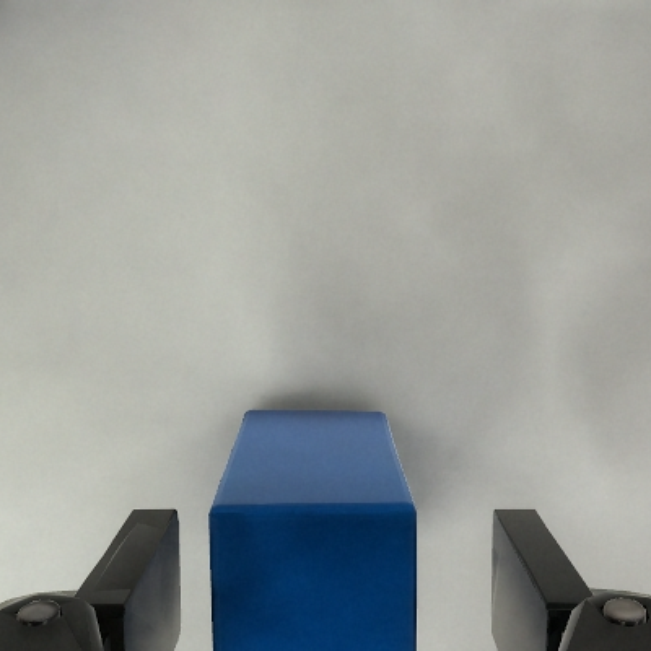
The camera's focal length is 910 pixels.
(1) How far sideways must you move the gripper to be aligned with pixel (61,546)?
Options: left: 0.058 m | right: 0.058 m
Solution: left: 0.058 m
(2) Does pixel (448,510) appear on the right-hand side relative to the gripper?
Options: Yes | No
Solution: Yes
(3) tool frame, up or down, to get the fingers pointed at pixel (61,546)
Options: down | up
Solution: down
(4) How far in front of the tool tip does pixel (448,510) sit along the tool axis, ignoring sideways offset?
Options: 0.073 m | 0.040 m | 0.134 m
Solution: 0.040 m
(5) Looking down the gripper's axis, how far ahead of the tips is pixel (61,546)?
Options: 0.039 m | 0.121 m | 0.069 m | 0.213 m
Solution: 0.039 m
